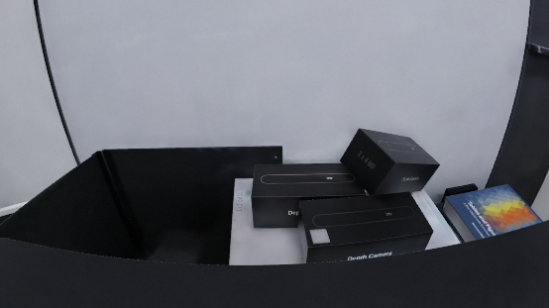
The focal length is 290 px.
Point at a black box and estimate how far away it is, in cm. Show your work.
Pixel: (271, 210)
Opposite edges: (250, 197), (365, 193)
Apparent size = sqrt((365 - 250)**2 + (197 - 193)**2) = 115 px
Actual size ~ 19.5 cm
Depth = focal length * actual size / apparent size = 290 * 19.5 / 115 = 49.2 cm
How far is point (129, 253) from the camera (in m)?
0.781
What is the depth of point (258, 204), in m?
0.481
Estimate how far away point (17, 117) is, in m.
0.659
